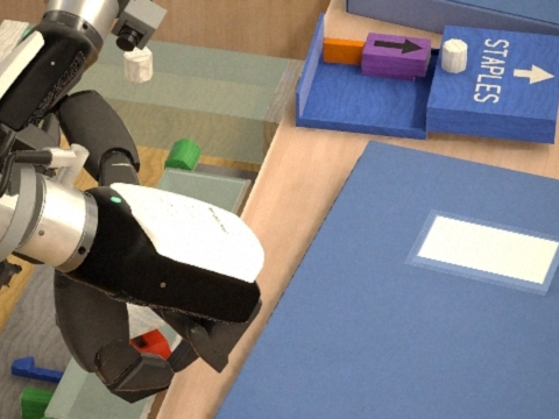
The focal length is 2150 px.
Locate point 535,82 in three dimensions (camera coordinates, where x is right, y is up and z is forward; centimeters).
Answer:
(19.4, 9.7, 163.3)

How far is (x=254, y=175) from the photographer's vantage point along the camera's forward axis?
1.703 meters

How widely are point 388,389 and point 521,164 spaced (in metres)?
0.307

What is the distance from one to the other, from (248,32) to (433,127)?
0.344 m

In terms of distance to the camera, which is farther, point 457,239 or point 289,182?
point 289,182

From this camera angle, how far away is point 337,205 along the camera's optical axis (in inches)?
59.39

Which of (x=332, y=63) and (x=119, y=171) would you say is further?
(x=332, y=63)

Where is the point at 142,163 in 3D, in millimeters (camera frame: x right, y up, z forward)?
(-114, 38, 1790)

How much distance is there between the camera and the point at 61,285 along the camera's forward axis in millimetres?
1312

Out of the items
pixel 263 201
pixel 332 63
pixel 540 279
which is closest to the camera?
pixel 540 279

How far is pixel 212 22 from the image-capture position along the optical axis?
1.929m

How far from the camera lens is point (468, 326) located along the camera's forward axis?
140.7 centimetres

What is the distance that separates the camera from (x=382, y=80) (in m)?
1.683

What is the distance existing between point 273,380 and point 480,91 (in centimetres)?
35.9

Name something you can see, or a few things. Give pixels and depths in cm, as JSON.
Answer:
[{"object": "purple block", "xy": [394, 55], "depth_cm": 167.2}]

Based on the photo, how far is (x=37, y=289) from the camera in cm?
165.8

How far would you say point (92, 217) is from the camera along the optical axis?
1255mm

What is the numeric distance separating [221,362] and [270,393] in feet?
0.200
